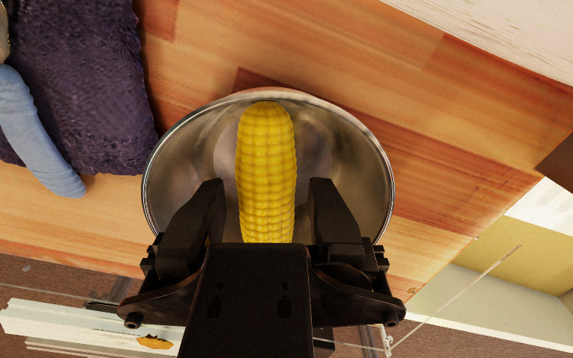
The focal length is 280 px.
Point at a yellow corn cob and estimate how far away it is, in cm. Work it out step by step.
Pixel: (263, 174)
Edges: (235, 172), (296, 172)
Apparent span = 296 - 235 = 61 px
Physical span ≈ 3.0 cm
Depth = focal length * physical span / apparent span = 280 * 3.0 / 61 = 13.8 cm
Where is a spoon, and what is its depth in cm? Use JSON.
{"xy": [45, 153], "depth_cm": 14.2}
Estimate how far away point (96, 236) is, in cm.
20.5
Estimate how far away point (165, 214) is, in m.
0.142
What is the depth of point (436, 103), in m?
0.148
